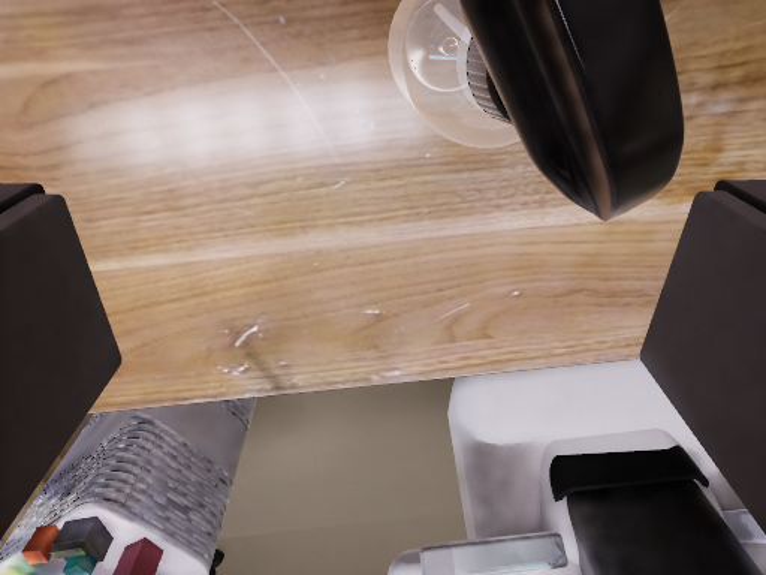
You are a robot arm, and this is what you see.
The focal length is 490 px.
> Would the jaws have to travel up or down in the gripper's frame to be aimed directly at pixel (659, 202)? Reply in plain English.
In the tool frame, pointing straight at pixel (659, 202) requires the gripper to move down.
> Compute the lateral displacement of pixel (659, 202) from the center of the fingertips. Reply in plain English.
Approximately 6.5 inches right.
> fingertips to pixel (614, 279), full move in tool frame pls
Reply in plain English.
The gripper should go 5.8 inches right, 4.8 inches down and 8.1 inches forward.
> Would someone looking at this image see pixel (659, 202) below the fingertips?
No.
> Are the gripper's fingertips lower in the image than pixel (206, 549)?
No.
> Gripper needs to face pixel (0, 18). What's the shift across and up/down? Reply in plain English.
Approximately 6.9 inches left and 0.9 inches up.
